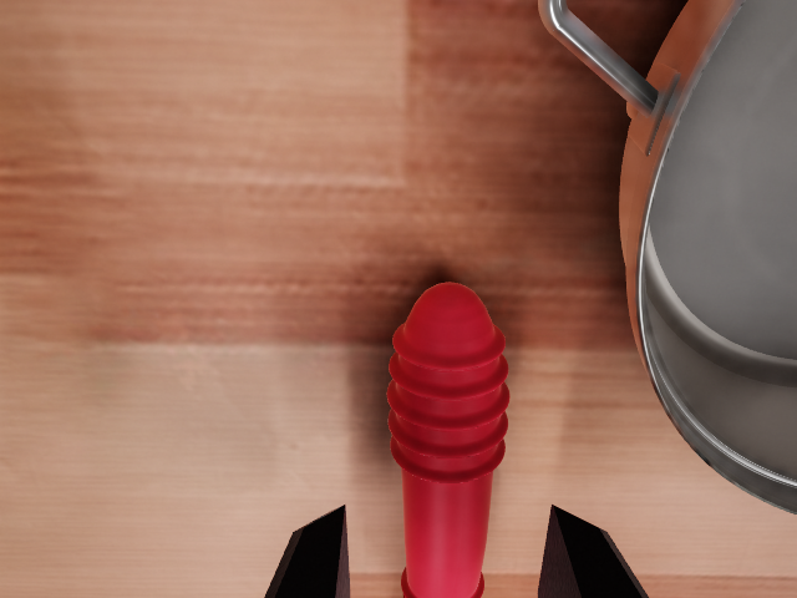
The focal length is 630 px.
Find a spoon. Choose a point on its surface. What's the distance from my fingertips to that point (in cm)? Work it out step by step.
Where the fingertips would meet: pixel (446, 550), depth ~ 11.9 cm
Spoon: pixel (465, 394), depth ~ 10.4 cm
Ahead = object depth - fingertip depth = 10.4 - 11.9 = -1.5 cm
Right of the fingertips ~ 0.2 cm
Down from the fingertips ~ -3.2 cm
Straight-line distance = sqrt(ahead**2 + right**2 + down**2) = sqrt((-1.5)**2 + 0.2**2 + (-3.2)**2) = 3.5 cm
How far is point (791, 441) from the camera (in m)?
0.111
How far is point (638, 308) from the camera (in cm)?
8.2
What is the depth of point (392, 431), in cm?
11.3
